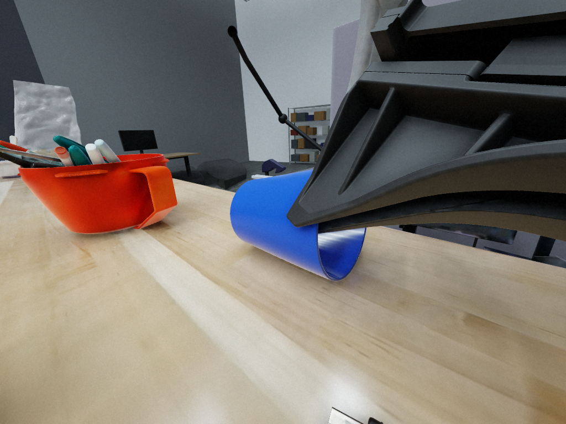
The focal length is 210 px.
The camera depth at the pale blue marker near (111, 159) is 0.220 meters.
In this photo, of pixel (355, 109) and pixel (113, 165), the more distant one is pixel (113, 165).
Of pixel (357, 99) and the red container near (133, 192), the one with the larger depth is the red container near (133, 192).
From the lens, pixel (106, 220) is about 0.240 meters away.
Pixel (142, 170) sits 0.224 meters from the camera.
Pixel (464, 192) has a depth from the camera of 0.088 meters.
The distance of the red container near (133, 192) from the pale blue marker near (111, 159) is about 0.040 meters.
By my estimate, pixel (485, 14) is 0.064 meters from the camera.
